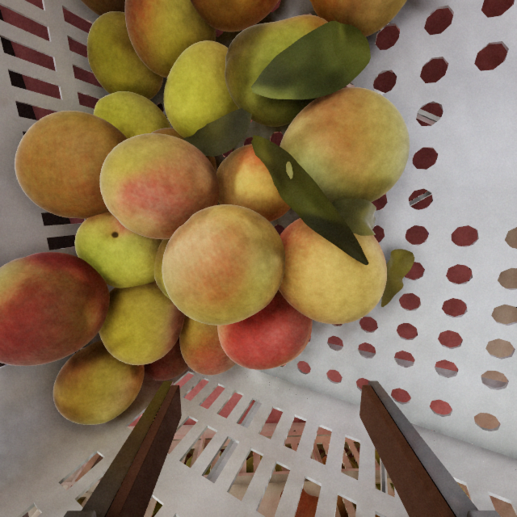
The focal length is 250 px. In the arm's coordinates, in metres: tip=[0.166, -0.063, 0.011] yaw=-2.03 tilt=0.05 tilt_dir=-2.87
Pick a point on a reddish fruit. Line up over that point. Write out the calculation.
Reddish fruit: at (69, 308)
Going straight down, the gripper lands at: (265, 349)
Offset right in the image: about -0.100 m
Offset up in the image: about 0.026 m
Image right, in the arm's axes = (cos(yaw), sin(yaw)) = (cos(-2.03), sin(-2.03)) = (-0.443, -0.896)
Image up, in the arm's axes = (-sin(yaw), cos(yaw)) = (0.896, -0.443)
Move = offset right * image right + offset up * image up = -0.100 * (-0.443, -0.896) + 0.026 * (0.896, -0.443) = (0.068, 0.078) m
Target = tip + move = (0.166, -0.063) + (0.068, 0.078) = (0.234, 0.015) m
Distance to move = sqrt(0.068^2 + 0.078^2) = 0.103 m
Already lined up (within 0.02 m)? 0.103 >= 0.02, so no
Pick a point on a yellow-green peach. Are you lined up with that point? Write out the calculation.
Yellow-green peach: at (136, 308)
Going straight down, the gripper lands at: (265, 349)
Offset right in the image: about -0.078 m
Offset up in the image: about 0.015 m
Image right, in the arm's axes = (cos(yaw), sin(yaw)) = (cos(-2.03), sin(-2.03)) = (-0.443, -0.896)
Image up, in the arm's axes = (-sin(yaw), cos(yaw)) = (0.896, -0.443)
Move = offset right * image right + offset up * image up = -0.078 * (-0.443, -0.896) + 0.015 * (0.896, -0.443) = (0.048, 0.063) m
Target = tip + move = (0.166, -0.063) + (0.048, 0.063) = (0.214, 0.000) m
Distance to move = sqrt(0.048^2 + 0.063^2) = 0.079 m
Lined up (within 0.02 m)? 0.079 >= 0.02, so no
